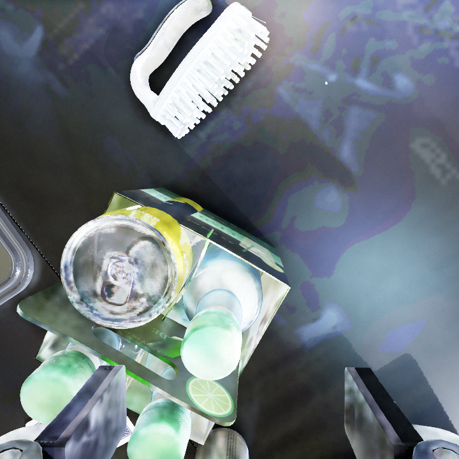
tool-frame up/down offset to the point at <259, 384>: down: 10.8 cm
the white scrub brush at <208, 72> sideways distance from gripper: left: 2.3 cm
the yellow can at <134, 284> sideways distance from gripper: left: 4.9 cm
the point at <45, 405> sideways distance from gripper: left: 8.2 cm
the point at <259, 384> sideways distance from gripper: right: 1.5 cm
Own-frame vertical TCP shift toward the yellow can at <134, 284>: up
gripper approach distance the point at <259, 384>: 20.2 cm
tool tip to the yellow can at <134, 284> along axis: 5.0 cm
